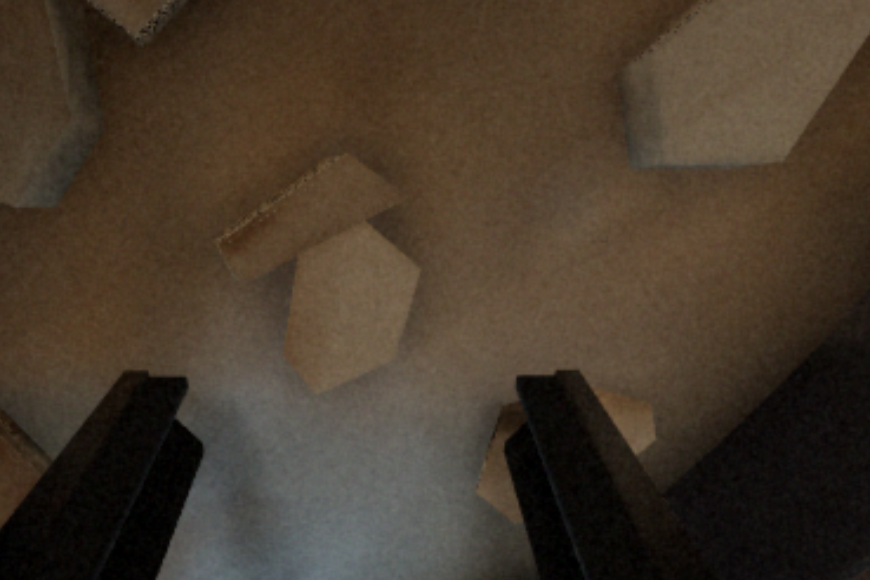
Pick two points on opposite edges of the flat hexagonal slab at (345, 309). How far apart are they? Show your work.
Physical size ≈ 2.5 cm
Opposite edges: (292, 294), (405, 327)
Apparent size = √((405 − 292)² + (327 − 294)²) = 118 px
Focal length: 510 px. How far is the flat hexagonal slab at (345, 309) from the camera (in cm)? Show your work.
Distance from the camera = focal length × physical size ÷ apparent size = 510 × 2.5 ÷ 118 = 10.8 cm
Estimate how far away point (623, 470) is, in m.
0.076
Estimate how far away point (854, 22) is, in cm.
8.5
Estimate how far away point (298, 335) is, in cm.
10.5
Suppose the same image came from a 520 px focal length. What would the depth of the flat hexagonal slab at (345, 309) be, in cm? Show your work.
Distance from the camera = focal length × physical size ÷ apparent size = 520 × 2.5 ÷ 118 = 11.0 cm
